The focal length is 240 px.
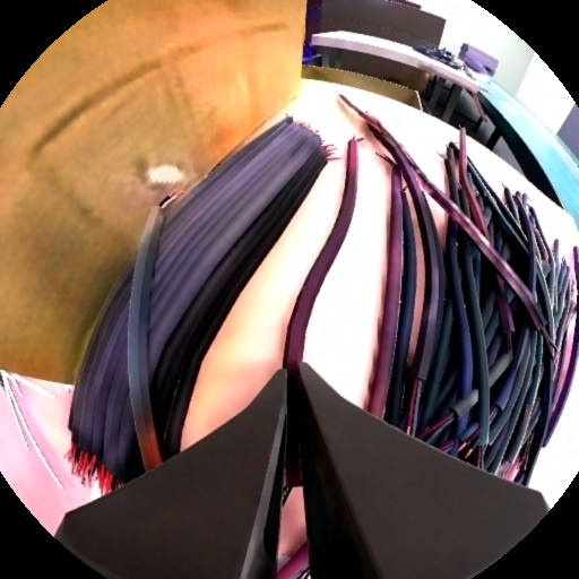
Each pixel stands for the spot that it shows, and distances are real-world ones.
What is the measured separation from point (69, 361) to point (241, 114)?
16.8cm

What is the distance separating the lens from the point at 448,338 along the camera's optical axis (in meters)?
0.082

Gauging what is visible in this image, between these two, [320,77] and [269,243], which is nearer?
[269,243]

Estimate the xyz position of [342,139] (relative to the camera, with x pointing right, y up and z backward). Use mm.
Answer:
(38, 109, -145)

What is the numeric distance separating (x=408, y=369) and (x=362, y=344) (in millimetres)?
24

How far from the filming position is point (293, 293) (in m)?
0.099

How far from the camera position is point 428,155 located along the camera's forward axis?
0.466ft

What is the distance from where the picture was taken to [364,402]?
0.268 feet

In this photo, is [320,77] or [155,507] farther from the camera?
[320,77]

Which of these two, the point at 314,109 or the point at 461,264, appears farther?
the point at 314,109

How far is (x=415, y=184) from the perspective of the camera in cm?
10.7

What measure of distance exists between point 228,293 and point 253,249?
0.021 m

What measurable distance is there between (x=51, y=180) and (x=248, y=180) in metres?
0.077

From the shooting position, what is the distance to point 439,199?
10.5 cm

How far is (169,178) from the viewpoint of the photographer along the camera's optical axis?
95 mm

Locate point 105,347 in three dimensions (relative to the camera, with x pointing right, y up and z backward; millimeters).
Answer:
(-69, -22, -68)

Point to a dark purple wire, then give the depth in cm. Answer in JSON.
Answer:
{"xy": [338, 236], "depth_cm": 10.2}

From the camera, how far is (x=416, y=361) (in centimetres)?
7.3
